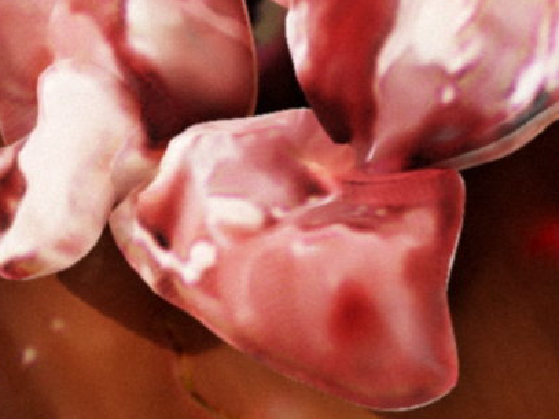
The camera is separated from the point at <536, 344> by 153 millimetres.
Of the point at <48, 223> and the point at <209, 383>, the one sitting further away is the point at <209, 383>.
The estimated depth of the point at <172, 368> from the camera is 159 millimetres.
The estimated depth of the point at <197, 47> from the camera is 144 millimetres.
